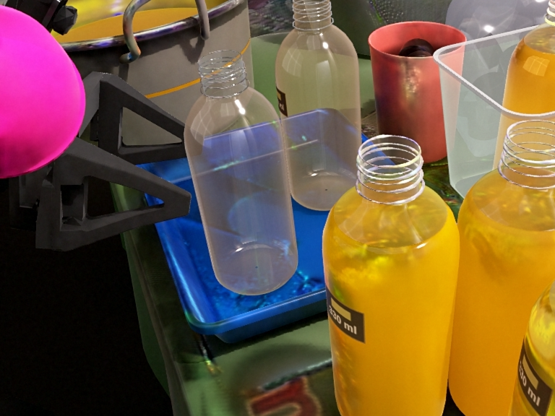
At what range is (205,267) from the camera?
0.467 meters

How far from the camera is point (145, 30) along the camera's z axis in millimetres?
510

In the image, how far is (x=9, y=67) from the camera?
0.202 meters

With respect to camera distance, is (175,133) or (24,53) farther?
(175,133)

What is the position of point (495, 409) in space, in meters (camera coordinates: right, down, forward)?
(0.111, 0.103, 0.319)

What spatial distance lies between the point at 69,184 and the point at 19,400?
0.823 m

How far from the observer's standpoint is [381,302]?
0.272m

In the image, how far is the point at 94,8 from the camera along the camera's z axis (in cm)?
73.1

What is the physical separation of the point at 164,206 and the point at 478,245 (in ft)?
0.590

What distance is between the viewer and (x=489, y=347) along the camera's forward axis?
0.978 feet

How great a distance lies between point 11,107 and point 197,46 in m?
0.366

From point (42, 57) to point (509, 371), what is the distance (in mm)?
248

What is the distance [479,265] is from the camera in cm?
27.8

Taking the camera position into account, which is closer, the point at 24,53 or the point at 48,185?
the point at 24,53

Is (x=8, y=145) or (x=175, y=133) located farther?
(x=175, y=133)

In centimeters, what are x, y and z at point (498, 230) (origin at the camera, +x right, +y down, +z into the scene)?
(9.4, 0.9, 26.6)

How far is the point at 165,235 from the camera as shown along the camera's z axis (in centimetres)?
45.2
